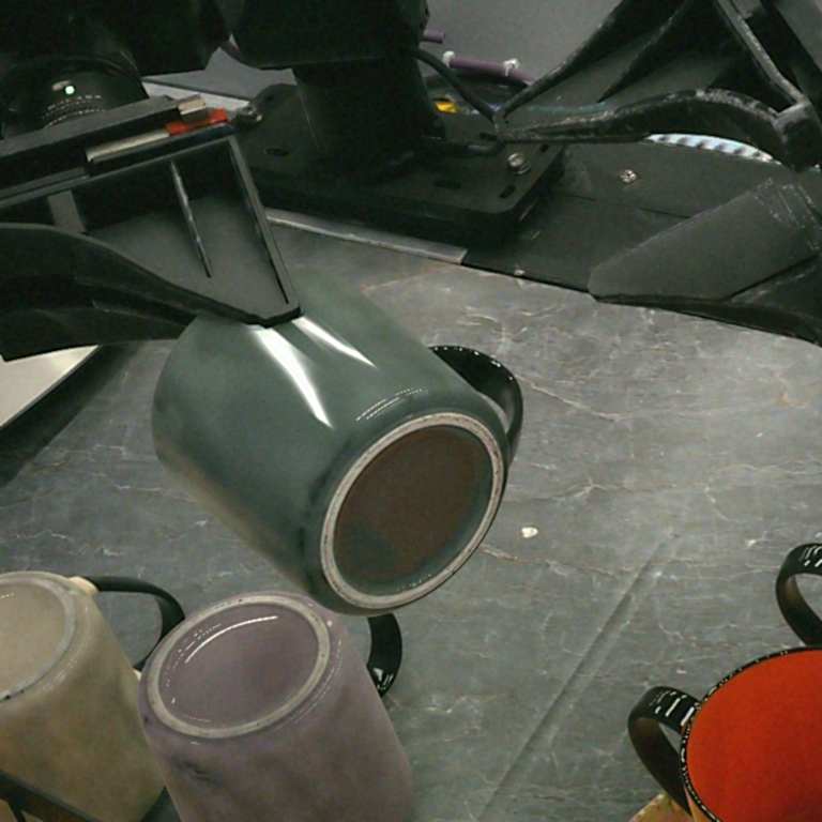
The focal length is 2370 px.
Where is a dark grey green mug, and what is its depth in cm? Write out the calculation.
Pixel: (290, 451)
Endpoints: (168, 354), (491, 526)
Size in the image = sqrt((491 - 168)^2 + (526 - 354)^2) = 366 px
Actual size ≈ 11.9 cm
Depth = focal length * actual size / size in the image = 2370 * 11.9 / 366 = 77.1 cm
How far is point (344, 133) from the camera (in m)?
1.188
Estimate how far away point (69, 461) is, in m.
1.132
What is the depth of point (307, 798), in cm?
86.9
